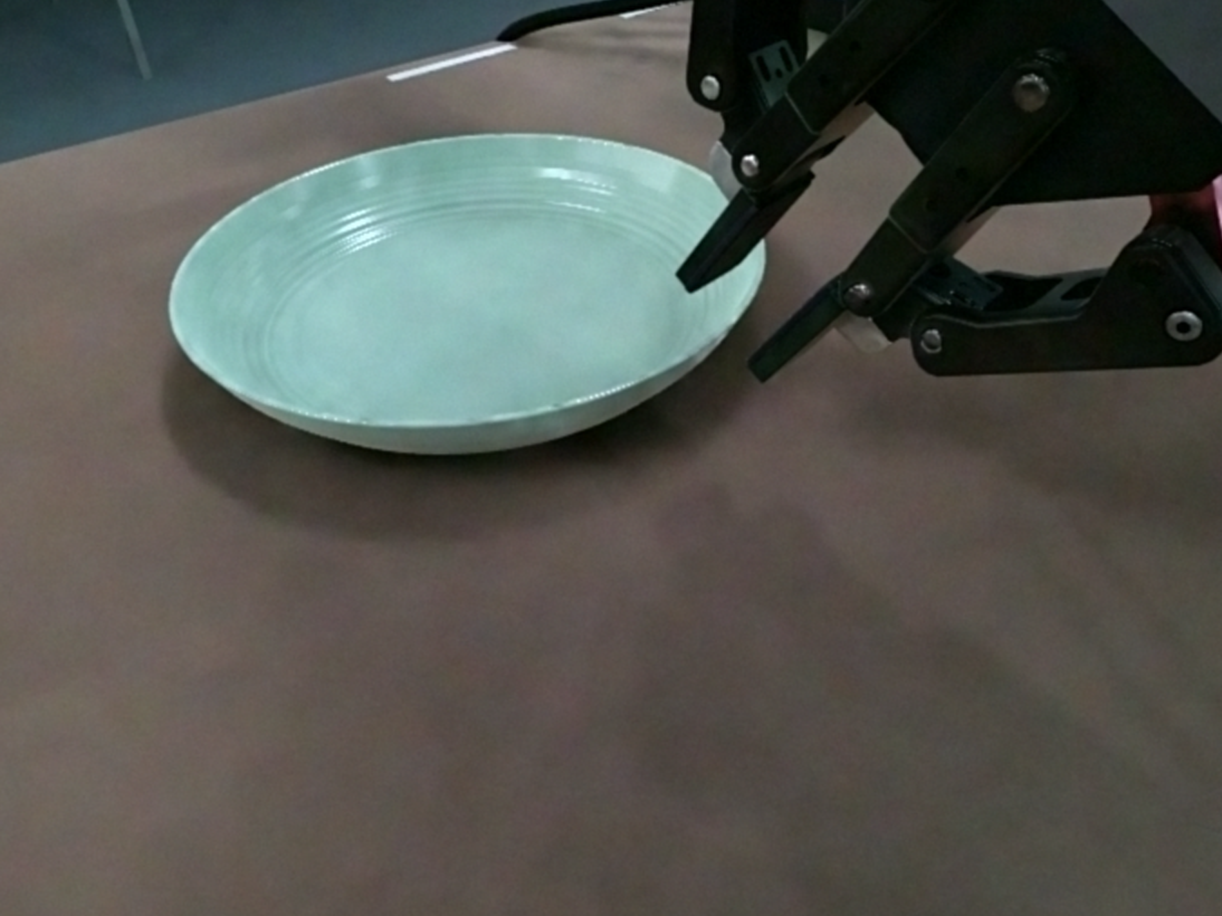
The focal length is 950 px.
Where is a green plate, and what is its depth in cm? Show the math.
Pixel: (346, 332)
Endpoints: (172, 327), (765, 261)
Size in the image = √((765 - 172)² + (327 - 261)²) = 597 px
True size ≈ 19.5 cm
Depth = focal length · true size / size in the image = 950 · 19.5 / 597 = 31.0 cm
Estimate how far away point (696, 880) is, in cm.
18.3
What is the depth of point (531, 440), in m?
0.273
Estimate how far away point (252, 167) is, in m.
0.461
